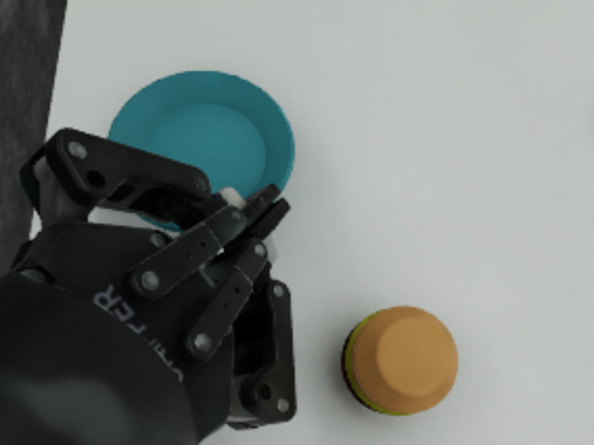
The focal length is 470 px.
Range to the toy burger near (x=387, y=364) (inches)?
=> 7.7 inches.
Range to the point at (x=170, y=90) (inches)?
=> 10.7 inches.
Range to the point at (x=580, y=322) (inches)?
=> 10.5 inches.
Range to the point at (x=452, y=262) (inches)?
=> 10.9 inches.
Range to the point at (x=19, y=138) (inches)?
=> 46.6 inches.
